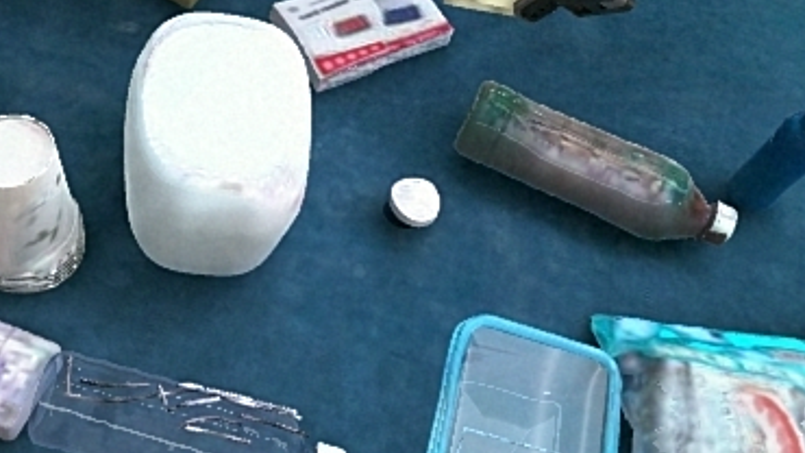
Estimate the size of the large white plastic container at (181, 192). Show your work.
Real size ≈ 17.4 cm
Edge pixels: (217, 13), (217, 276)
Size in pixels = 276 − 13 = 263 px
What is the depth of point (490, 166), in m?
0.759
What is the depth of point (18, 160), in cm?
56.7
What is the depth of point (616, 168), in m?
0.731
